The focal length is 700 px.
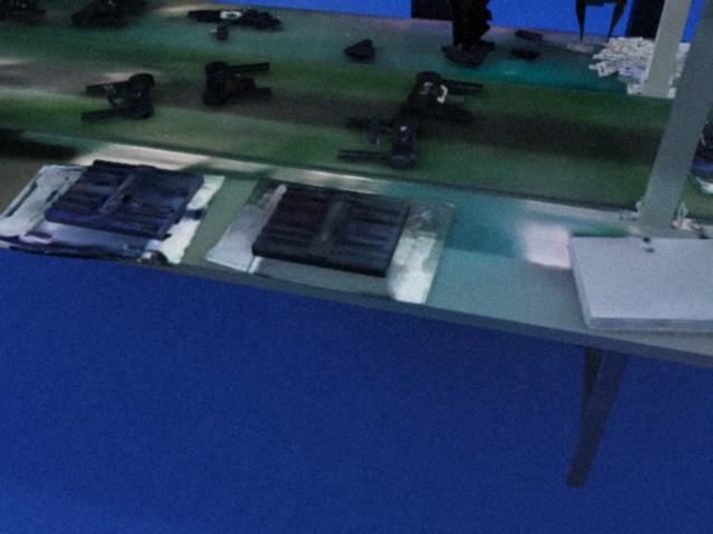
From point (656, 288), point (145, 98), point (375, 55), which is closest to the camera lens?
point (656, 288)

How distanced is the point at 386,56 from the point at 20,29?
0.976m

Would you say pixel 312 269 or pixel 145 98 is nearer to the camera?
pixel 312 269

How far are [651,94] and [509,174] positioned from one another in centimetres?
43.3

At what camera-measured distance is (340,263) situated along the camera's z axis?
1086 mm

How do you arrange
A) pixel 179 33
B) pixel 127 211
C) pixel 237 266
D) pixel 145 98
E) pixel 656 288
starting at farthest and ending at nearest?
pixel 179 33 → pixel 145 98 → pixel 127 211 → pixel 237 266 → pixel 656 288

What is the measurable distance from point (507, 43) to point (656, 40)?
0.373 meters

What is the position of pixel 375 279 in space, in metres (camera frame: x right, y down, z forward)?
(0.030, 0.020, 1.079)

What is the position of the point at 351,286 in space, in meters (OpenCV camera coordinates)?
(-0.008, 0.030, 1.069)

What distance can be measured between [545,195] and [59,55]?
4.030 feet

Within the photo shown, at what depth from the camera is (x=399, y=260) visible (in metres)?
1.110

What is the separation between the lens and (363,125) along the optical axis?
1.401 meters

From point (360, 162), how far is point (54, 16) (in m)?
1.114

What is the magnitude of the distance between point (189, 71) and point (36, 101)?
1.120 feet

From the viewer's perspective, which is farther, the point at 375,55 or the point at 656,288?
the point at 375,55

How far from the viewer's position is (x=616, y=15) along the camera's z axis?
5.081 ft

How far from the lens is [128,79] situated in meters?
1.607

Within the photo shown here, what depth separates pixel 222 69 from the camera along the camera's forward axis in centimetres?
158.1

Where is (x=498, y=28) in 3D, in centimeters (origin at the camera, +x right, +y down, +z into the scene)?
(35.5, -59.7, 174.9)

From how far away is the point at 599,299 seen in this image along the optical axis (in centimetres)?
100.1

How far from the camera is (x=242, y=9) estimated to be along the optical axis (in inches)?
71.71

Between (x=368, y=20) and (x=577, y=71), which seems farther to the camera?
(x=368, y=20)

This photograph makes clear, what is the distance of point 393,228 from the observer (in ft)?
3.751
